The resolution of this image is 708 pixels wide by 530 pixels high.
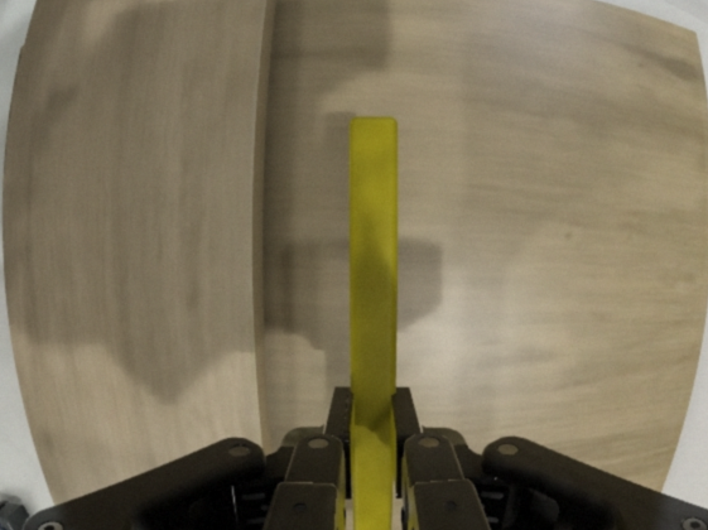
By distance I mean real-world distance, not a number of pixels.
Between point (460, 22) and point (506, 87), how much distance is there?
4.2 centimetres

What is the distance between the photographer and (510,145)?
18.0 cm

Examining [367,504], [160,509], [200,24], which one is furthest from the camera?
[200,24]

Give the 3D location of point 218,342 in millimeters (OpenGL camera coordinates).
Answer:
(-62, -35, -175)

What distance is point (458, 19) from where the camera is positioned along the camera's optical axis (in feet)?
0.573

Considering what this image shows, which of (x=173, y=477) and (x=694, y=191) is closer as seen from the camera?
(x=173, y=477)

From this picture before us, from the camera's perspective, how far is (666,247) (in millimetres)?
180

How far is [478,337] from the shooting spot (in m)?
0.189

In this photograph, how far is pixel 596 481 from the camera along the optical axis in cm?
6.4

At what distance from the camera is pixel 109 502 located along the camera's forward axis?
5.8 cm

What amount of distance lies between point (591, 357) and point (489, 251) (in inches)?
3.36

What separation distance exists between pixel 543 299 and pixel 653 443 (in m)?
0.139

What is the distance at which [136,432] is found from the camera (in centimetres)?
18.3

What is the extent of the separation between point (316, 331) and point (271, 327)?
2.2cm

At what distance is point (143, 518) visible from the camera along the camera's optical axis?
59 millimetres

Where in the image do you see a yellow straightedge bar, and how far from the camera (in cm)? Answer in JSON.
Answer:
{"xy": [364, 205], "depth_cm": 12.0}

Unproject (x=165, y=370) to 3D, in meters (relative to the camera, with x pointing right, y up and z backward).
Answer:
(-0.093, -0.051, -0.178)

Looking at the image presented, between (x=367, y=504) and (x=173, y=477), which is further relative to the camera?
(x=367, y=504)
